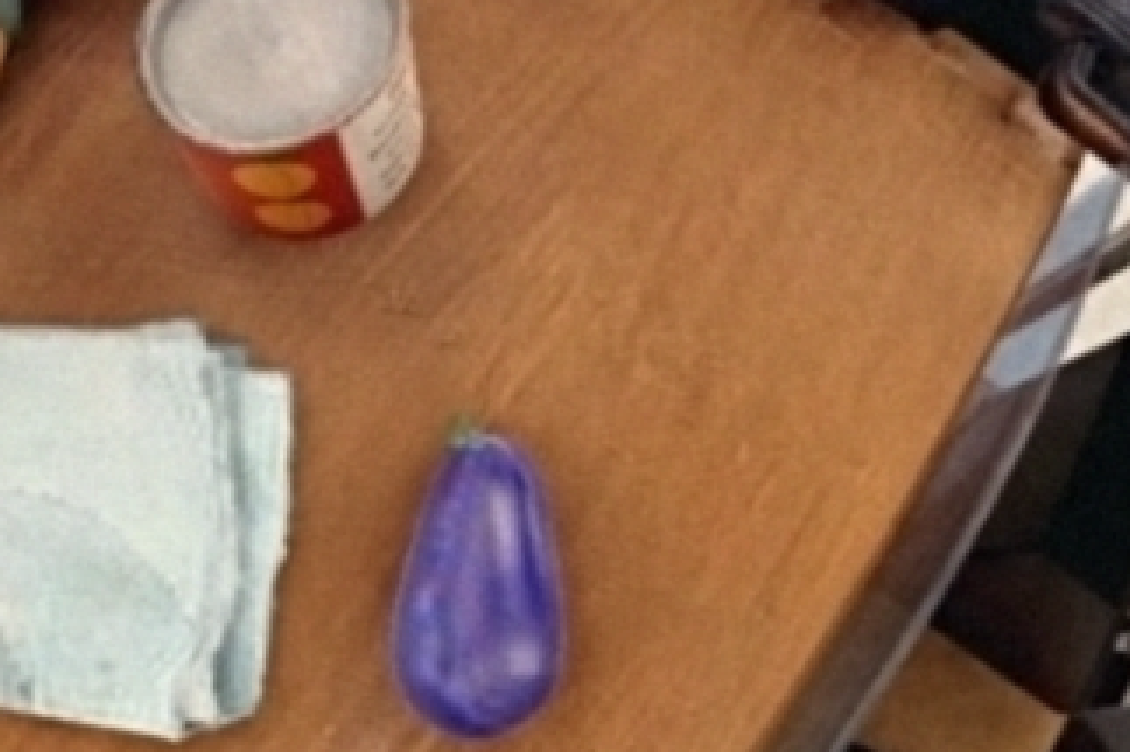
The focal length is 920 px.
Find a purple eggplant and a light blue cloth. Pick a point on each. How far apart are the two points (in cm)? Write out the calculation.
Purple eggplant: at (484, 533), depth ≈ 19.6 cm
Light blue cloth: at (5, 582), depth ≈ 21.2 cm
Gap across the image ≈ 13.1 cm
Depth gap = 21.2 - 19.6 = 1.6 cm
Distance = sqrt(gap across the image^2 + depth gap^2) = sqrt(13.1^2 + 1.6^2) = 13.2 cm
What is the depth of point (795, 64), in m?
0.27
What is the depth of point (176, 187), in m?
0.25
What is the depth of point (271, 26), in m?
0.21
